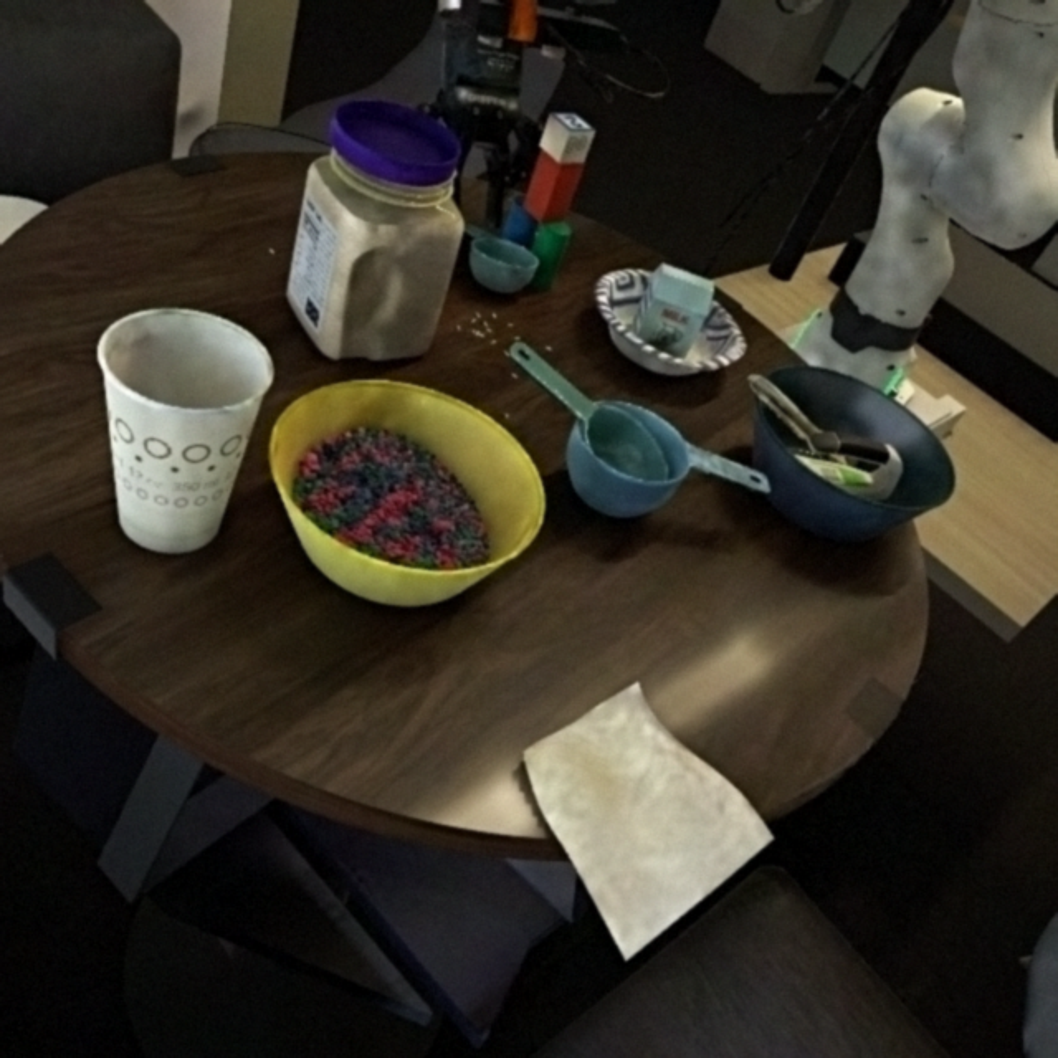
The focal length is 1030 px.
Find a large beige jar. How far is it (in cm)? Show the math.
Location: (390, 296)
Endpoints: (294, 246), (451, 275)
Size in the image = sqrt((451 - 294)^2 + (275 - 246)^2) = 160 px
Actual size ≈ 12.4 cm
Distance from the camera = focal length * actual size / size in the image = 1030 * 12.4 / 160 = 79.8 cm
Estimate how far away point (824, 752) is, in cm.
66.7
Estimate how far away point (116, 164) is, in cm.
199.3
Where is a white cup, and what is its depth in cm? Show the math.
Location: (214, 399)
Endpoints: (178, 309), (209, 542)
Size in the image = sqrt((209 - 178)^2 + (542 - 309)^2) = 235 px
Actual size ≈ 13.8 cm
Distance from the camera = focal length * actual size / size in the image = 1030 * 13.8 / 235 = 60.5 cm
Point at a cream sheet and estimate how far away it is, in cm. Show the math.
Location: (653, 789)
Endpoints: (570, 725), (700, 899)
Size in the image = sqrt((700 - 570)^2 + (899 - 725)^2) = 217 px
Actual size ≈ 12.0 cm
Distance from the camera = focal length * actual size / size in the image = 1030 * 12.0 / 217 = 57.0 cm
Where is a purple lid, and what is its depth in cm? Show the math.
Location: (356, 128)
Endpoints: (332, 122), (456, 163)
Size in the image = sqrt((456 - 332)^2 + (163 - 122)^2) = 131 px
Actual size ≈ 8.8 cm
Distance from the camera = focal length * actual size / size in the image = 1030 * 8.8 / 131 = 69.2 cm
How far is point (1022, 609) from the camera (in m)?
1.30
